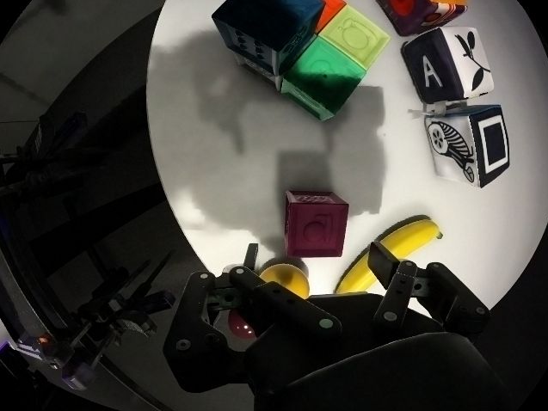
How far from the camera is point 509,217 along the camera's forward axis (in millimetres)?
254

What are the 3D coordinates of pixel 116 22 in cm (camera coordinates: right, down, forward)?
(-79.5, -92.3, 61.9)

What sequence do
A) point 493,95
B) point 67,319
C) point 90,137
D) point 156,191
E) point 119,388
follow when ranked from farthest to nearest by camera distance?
point 90,137, point 156,191, point 493,95, point 119,388, point 67,319

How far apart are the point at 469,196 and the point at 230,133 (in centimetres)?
35.1

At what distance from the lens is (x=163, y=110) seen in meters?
0.21

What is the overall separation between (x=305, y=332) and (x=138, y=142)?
1144 mm

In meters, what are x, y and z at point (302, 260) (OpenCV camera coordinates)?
(0.035, 0.067, 0.262)

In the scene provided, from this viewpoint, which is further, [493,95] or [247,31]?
[493,95]

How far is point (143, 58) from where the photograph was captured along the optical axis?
790 millimetres

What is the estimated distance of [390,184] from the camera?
0.24 meters

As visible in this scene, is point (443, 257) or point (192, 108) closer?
point (192, 108)

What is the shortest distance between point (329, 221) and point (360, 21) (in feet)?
0.65

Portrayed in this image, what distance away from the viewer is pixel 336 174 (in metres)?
0.23

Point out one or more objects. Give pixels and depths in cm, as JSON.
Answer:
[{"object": "yellow banana", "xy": [416, 239], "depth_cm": 21.8}, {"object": "light green building block", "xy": [356, 35], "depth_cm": 14.6}]

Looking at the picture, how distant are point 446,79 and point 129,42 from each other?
52.83 inches

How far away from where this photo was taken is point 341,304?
0.285 ft

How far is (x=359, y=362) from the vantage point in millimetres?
35

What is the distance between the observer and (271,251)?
25.8 centimetres
